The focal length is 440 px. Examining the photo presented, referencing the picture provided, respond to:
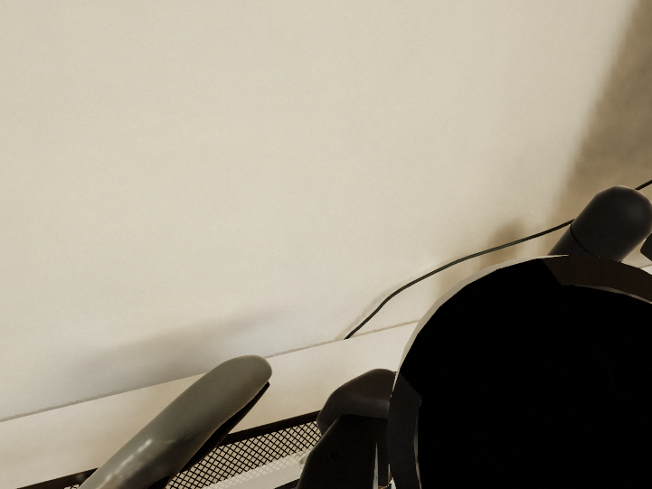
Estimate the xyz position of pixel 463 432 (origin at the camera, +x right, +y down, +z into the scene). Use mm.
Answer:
(6, 8, 20)

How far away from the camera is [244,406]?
0.177 meters

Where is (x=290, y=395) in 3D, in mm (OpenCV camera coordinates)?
(-25, 118, 362)

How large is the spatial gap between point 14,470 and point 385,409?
0.340 metres

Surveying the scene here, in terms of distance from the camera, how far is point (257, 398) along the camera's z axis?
177mm

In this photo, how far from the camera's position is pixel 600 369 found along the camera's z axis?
0.018m

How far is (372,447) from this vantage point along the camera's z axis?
0.254ft

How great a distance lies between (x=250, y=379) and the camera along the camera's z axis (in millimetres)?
167

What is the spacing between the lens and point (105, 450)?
331 millimetres

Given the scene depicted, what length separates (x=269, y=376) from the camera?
171 millimetres

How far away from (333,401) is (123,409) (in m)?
0.321

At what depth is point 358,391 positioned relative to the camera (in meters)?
0.084

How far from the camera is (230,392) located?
0.165 m

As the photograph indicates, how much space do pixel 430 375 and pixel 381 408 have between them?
0.067m

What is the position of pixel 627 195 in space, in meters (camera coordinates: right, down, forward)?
(0.206, -0.033, 0.280)
